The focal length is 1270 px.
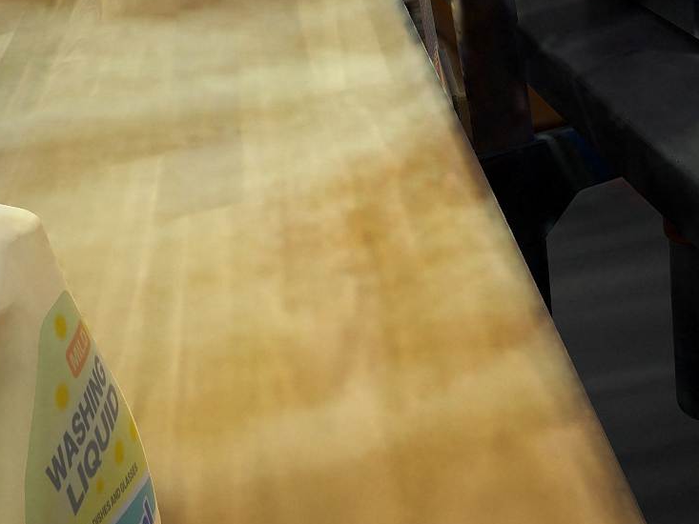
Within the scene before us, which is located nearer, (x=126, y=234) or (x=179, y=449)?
(x=179, y=449)

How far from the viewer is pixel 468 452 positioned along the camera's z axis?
24.7 cm

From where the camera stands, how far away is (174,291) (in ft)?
1.082

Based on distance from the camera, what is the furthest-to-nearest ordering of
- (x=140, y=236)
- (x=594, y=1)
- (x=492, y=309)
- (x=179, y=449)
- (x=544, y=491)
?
(x=594, y=1)
(x=140, y=236)
(x=492, y=309)
(x=179, y=449)
(x=544, y=491)

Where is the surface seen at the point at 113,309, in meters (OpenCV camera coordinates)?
(-0.061, 0.012, 0.328)

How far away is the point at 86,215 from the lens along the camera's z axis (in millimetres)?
385

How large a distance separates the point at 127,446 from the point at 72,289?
0.129 m

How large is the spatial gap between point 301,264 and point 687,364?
0.251m

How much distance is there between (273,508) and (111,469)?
41 millimetres

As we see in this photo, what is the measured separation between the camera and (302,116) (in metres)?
0.422

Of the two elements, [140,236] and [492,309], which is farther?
[140,236]

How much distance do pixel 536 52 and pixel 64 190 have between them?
0.539 feet

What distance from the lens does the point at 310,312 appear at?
30.6cm

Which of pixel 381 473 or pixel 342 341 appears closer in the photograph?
pixel 381 473

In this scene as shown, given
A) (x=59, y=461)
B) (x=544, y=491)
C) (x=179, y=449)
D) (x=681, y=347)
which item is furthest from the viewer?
(x=681, y=347)

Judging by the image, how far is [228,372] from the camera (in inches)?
11.38

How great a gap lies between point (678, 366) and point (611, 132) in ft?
0.597

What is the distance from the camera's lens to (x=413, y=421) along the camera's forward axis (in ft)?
0.849

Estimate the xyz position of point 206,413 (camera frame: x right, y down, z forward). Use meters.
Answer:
(-0.031, 0.033, 0.276)

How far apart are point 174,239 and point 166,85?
13.8cm

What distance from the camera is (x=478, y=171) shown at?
0.358m

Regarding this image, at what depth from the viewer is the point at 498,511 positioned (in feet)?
0.754

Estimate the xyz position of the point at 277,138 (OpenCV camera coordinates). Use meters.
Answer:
(-0.023, -0.040, 0.410)
